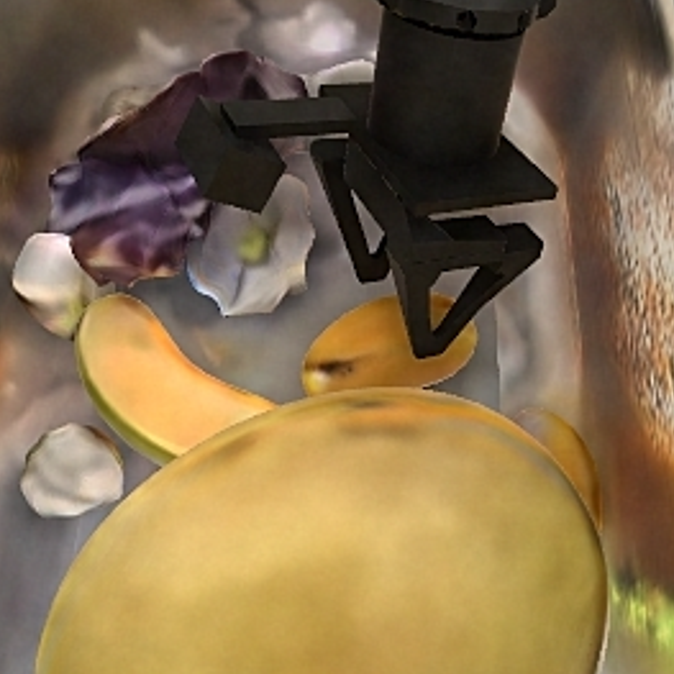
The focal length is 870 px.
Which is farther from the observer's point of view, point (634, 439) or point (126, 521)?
point (634, 439)

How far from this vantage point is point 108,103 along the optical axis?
0.515 meters

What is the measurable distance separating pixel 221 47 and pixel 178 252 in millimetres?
133

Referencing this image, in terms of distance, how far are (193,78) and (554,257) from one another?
224mm

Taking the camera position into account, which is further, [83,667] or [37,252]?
[37,252]

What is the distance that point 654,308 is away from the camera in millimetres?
329

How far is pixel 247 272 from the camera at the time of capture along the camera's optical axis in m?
0.473

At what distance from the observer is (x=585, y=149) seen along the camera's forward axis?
43.4cm

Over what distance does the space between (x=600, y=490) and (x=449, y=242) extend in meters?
0.141

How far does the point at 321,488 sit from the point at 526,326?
0.215 meters

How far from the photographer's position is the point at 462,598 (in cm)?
27.2

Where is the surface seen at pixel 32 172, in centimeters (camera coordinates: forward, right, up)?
(47.1, -15.5, 8.6)

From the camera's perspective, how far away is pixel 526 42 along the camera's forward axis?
1.526ft

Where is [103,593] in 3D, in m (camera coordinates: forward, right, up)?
(0.289, -0.071, -0.080)

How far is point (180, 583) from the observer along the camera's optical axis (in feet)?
0.909

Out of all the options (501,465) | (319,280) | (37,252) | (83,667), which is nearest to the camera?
(83,667)

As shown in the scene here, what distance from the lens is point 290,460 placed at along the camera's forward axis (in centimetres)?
29.8
